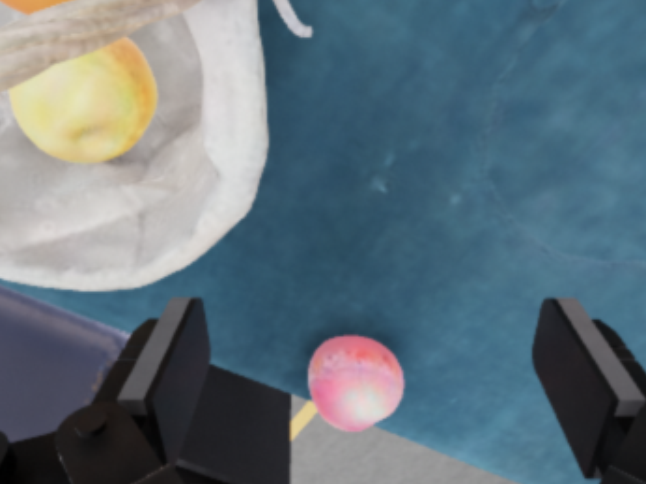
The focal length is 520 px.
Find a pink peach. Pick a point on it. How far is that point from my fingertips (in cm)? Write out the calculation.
Where the fingertips would meet: at (371, 313), depth ≈ 14.0 cm
Pink peach: at (337, 374), depth ≈ 38.9 cm
Ahead = object depth - fingertip depth = 38.9 - 14.0 = 24.9 cm
Right of the fingertips ≈ -1.4 cm
Down from the fingertips ≈ 7.4 cm
Straight-line distance = sqrt(ahead^2 + right^2 + down^2) = sqrt(24.9^2 + (-1.4)^2 + 7.4^2) = 26.0 cm
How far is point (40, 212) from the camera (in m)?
0.28
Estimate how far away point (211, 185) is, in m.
0.26
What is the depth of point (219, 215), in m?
0.25
